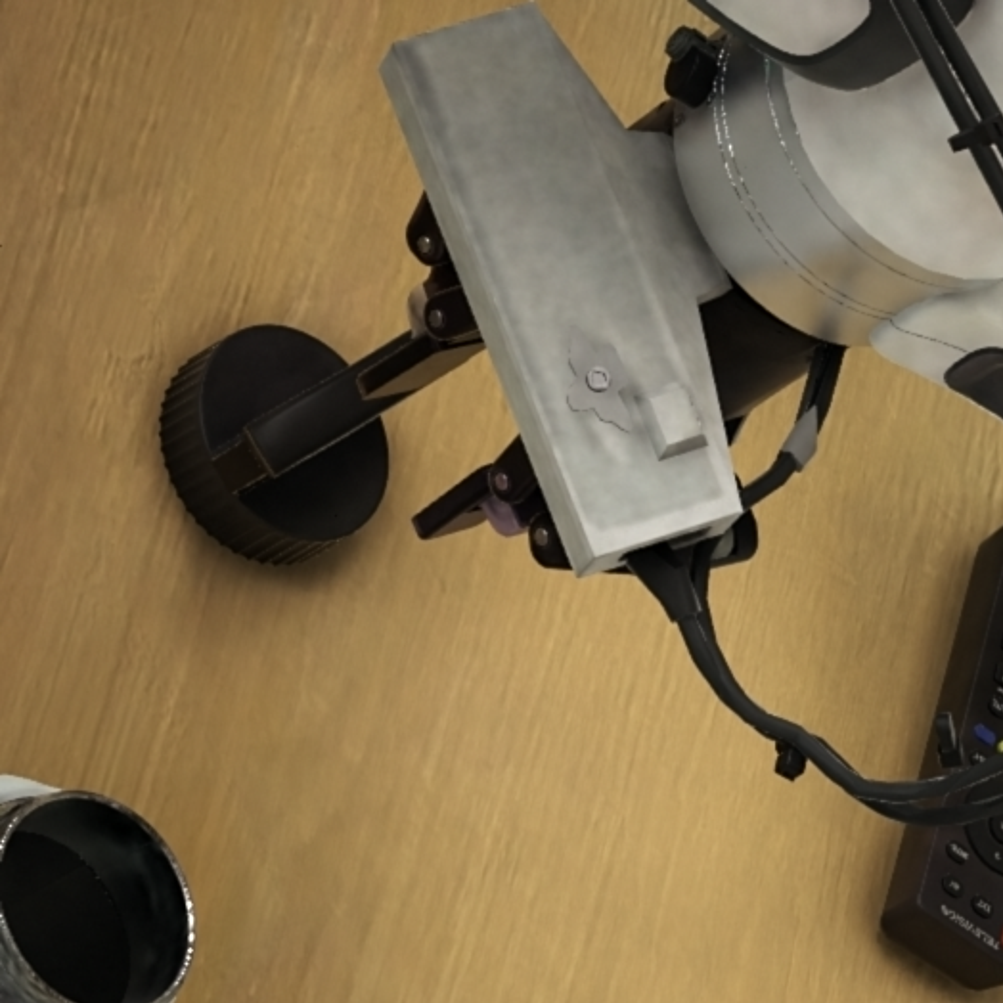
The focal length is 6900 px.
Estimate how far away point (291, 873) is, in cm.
197.8
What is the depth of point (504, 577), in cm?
207.0
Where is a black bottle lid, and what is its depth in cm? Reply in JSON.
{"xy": [255, 412], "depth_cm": 199.9}
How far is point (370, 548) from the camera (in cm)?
203.9
